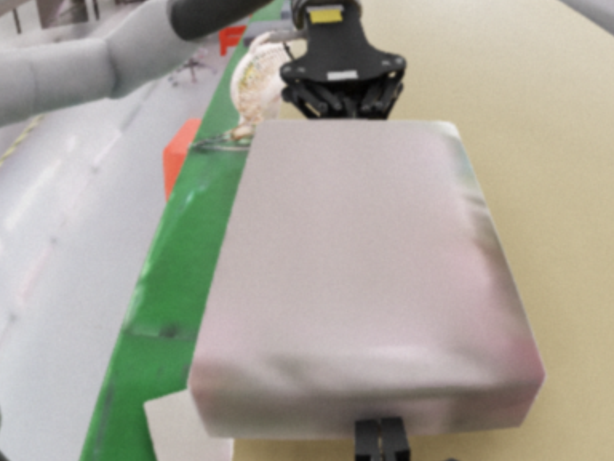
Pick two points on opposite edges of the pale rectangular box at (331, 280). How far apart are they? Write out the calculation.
Actual size ≈ 11.9 cm
Opposite edges: (213, 280), (514, 280)
Size in pixels = 514 − 213 = 301 px
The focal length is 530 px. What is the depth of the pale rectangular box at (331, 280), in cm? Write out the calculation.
Depth = focal length × actual size / size in pixels = 530 × 11.9 / 301 = 21.0 cm
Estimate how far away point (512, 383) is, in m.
0.162
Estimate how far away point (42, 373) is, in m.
1.565
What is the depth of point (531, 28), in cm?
70.6
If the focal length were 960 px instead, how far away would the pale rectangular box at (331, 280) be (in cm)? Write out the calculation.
Depth = focal length × actual size / size in pixels = 960 × 11.9 / 301 = 38.0 cm
